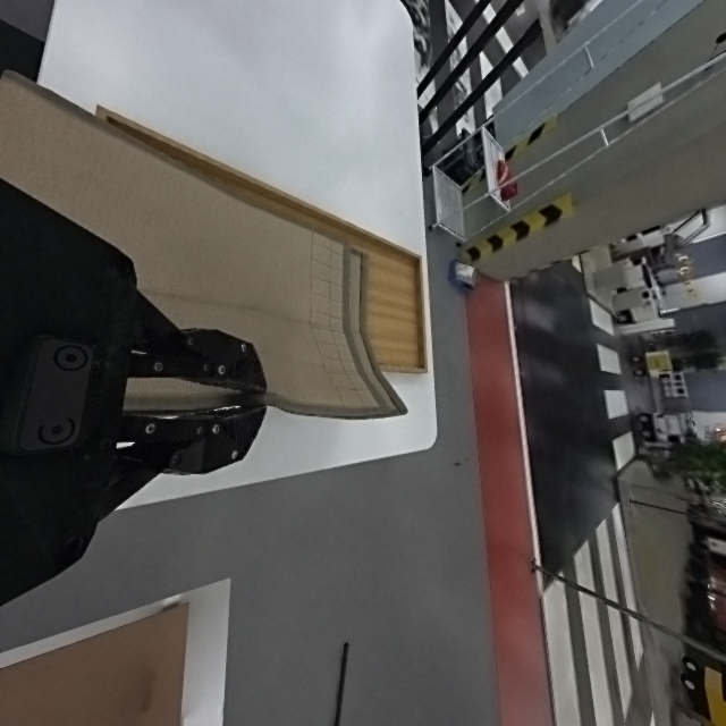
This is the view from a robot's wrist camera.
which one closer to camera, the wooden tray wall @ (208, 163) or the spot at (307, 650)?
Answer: wooden tray wall @ (208, 163)
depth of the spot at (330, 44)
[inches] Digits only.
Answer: 19.6
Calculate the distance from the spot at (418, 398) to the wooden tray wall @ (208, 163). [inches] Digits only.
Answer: 19.6
